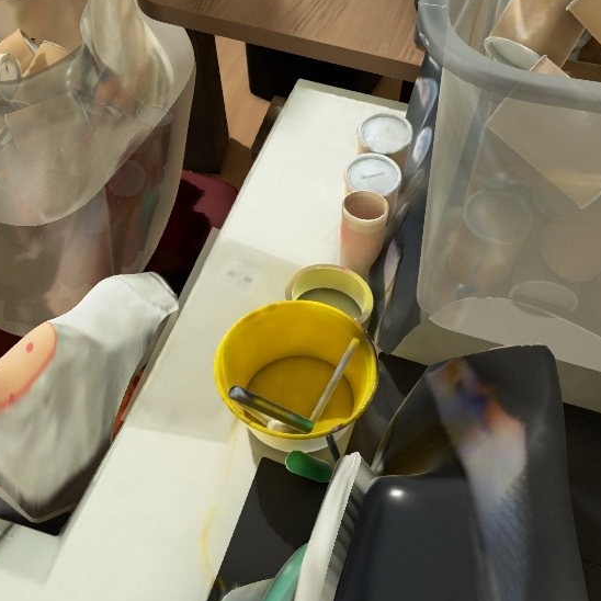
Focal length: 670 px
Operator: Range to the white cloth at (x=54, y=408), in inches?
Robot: 28.6
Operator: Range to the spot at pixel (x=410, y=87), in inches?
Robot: 56.7
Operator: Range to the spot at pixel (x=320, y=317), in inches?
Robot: 27.7
